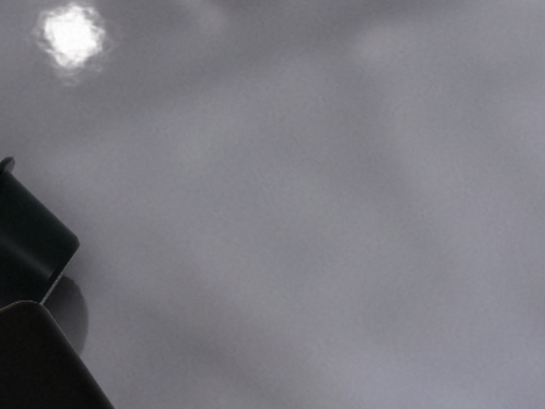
A straight line from the surface at (325, 394) to the capsule at (30, 239) would be 0.08 m long.
The depth of the surface at (203, 154) is 0.33 m.
The depth of the surface at (122, 400) is 0.30 m.
The range from the camera to the surface at (211, 91) is 0.34 m.
From where the picture was taken, the surface at (343, 108) is about 0.34 m away.
From the lens, the surface at (163, 290) is about 0.31 m away.
The image puts the surface at (325, 394) at a depth of 0.30 m.
From the viewpoint of this photo, the capsule at (30, 239) is 0.29 m away.
